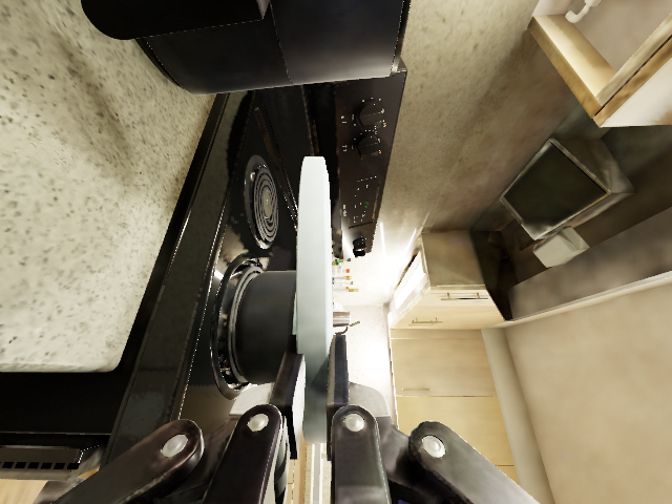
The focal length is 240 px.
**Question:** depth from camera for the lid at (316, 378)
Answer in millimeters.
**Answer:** 94 millimeters.

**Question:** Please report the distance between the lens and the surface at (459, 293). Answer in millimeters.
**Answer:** 1089 millimeters.

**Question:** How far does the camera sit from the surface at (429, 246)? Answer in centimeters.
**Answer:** 114.0 centimeters.

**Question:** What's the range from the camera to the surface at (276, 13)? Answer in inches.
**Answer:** 9.2 inches.

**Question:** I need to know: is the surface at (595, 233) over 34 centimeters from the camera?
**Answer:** Yes.

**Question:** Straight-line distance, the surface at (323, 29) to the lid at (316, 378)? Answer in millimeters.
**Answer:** 317 millimeters.

